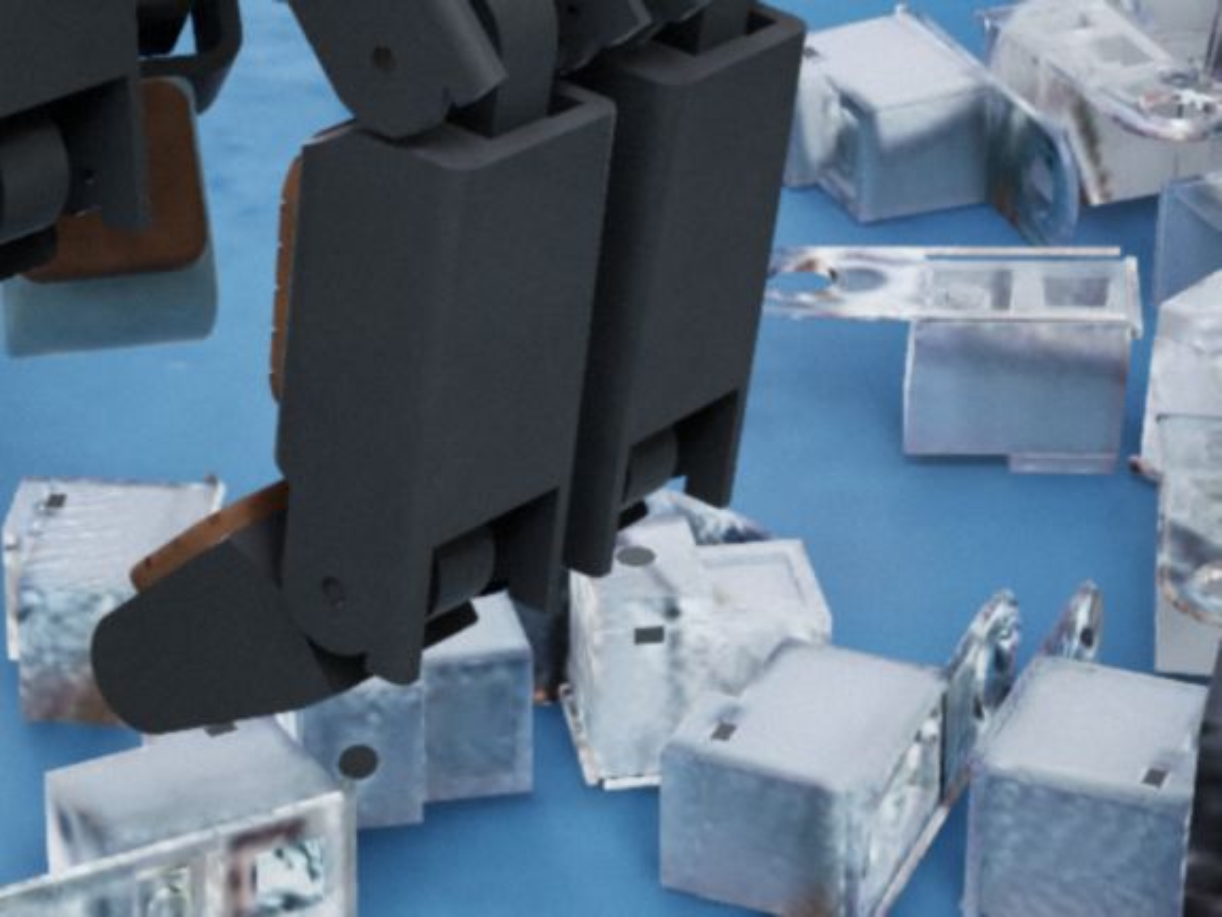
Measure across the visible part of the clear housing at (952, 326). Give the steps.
True span ≈ 2.4 cm
Edge pixels: (951, 453), (953, 248)
Span in pixels = √((953 − 951)² + (453 − 248)²) = 205 px
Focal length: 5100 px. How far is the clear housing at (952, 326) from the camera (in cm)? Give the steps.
Distance = focal length × true span / span in pixels = 5100 × 2.4 / 205 = 59.7 cm
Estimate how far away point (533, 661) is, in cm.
53.0
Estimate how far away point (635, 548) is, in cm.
51.6
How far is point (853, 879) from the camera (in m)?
0.489
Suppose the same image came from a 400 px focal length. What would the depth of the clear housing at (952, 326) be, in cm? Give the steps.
Distance = focal length × true span / span in pixels = 400 × 2.4 / 205 = 4.7 cm
